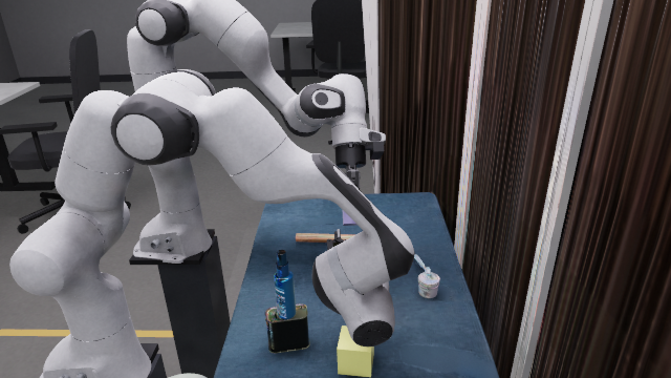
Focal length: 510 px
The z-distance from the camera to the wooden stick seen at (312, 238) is 1.512 m.
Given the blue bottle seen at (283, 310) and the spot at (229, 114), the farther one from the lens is the blue bottle seen at (283, 310).
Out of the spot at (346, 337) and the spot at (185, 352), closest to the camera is the spot at (346, 337).
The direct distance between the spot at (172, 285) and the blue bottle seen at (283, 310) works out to 0.563 m.
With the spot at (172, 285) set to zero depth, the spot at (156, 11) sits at -0.389 m.
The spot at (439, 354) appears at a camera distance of 1.104 m.
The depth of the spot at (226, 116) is 0.734 m.
